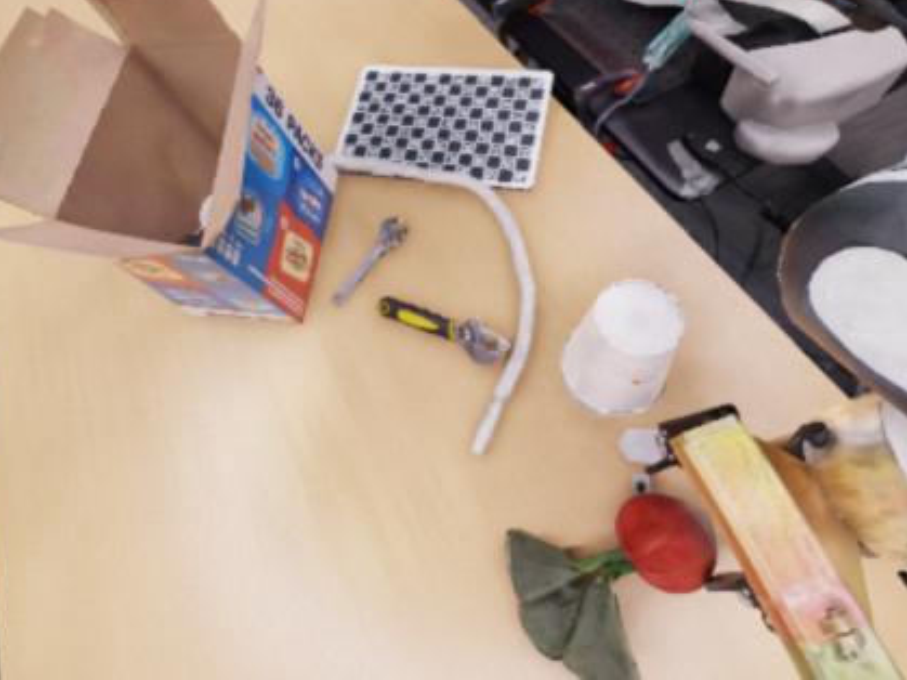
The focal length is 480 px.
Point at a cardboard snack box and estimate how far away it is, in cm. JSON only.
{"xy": [46, 118], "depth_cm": 47.5}
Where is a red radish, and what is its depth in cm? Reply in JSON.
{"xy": [656, 553], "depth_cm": 40.1}
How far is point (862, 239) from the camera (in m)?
0.206
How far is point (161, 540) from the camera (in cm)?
54.5
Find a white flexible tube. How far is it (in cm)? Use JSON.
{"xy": [509, 226], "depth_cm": 61.2}
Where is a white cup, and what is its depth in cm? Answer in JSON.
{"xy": [637, 323], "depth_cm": 34.7}
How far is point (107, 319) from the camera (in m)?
0.685
